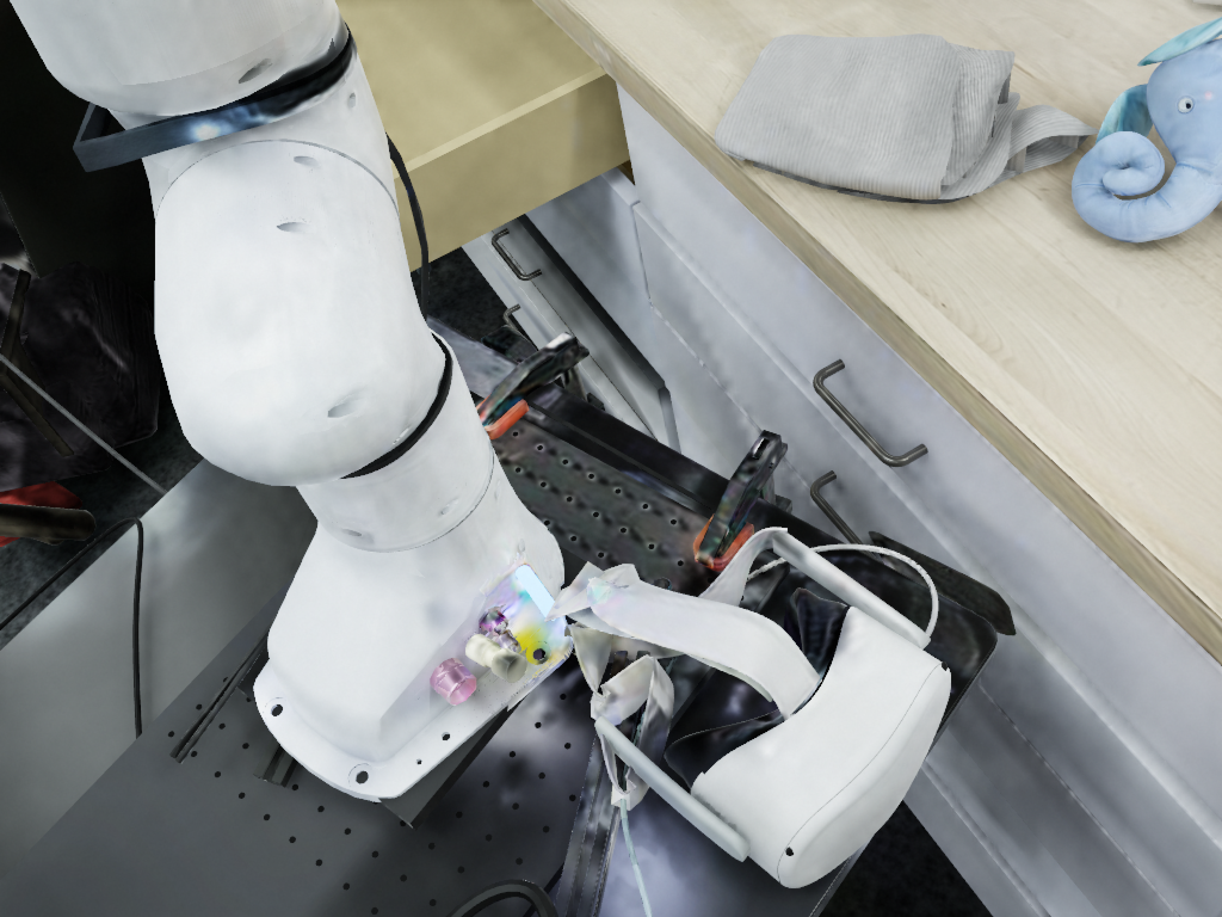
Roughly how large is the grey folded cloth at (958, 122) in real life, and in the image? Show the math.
True span: about 25.6 cm
Opposite edges: (734, 98), (1086, 137)
Span in pixels = sqrt((1086 - 734)^2 + (137 - 98)^2) = 354 px
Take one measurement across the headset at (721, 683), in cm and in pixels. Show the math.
True span: about 23.0 cm
Opposite edges: (577, 575), (893, 812)
Span in pixels = sqrt((893 - 577)^2 + (812 - 575)^2) = 395 px
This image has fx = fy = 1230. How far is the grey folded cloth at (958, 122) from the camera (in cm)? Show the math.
Depth = focal length * true span / span in pixels = 1230 * 25.6 / 354 = 88.9 cm
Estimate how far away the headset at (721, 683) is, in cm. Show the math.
Depth = focal length * true span / span in pixels = 1230 * 23.0 / 395 = 71.6 cm
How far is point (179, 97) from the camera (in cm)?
44.5
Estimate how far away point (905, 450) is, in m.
0.938
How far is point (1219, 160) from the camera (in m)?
0.769
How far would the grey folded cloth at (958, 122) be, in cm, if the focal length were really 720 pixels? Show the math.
Depth = focal length * true span / span in pixels = 720 * 25.6 / 354 = 52.1 cm
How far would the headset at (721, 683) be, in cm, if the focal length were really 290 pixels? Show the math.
Depth = focal length * true span / span in pixels = 290 * 23.0 / 395 = 16.9 cm
